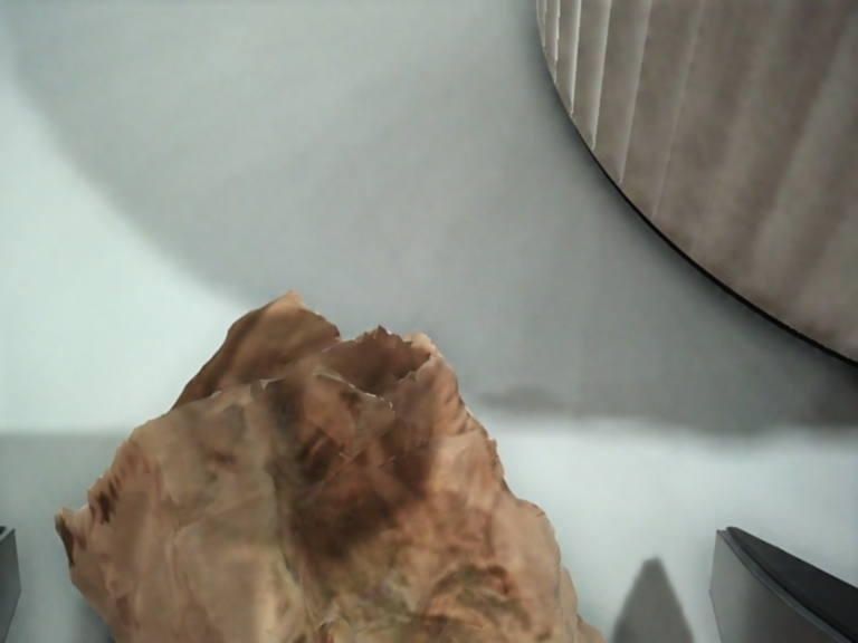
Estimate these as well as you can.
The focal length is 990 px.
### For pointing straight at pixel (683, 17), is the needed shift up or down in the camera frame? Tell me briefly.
Up, in the camera frame.

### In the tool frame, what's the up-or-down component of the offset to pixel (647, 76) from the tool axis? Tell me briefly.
Pixel (647, 76) is 2.3 inches up.

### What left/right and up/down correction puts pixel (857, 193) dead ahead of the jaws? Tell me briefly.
Translate 2.5 inches to the right and 1.8 inches up.

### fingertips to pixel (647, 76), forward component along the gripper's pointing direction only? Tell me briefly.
1.6 inches forward.

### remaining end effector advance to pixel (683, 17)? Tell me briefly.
Pixel (683, 17): 1.1 inches.

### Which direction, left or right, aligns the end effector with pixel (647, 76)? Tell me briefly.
That's right.

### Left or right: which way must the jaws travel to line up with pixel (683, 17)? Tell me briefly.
Right, I think.

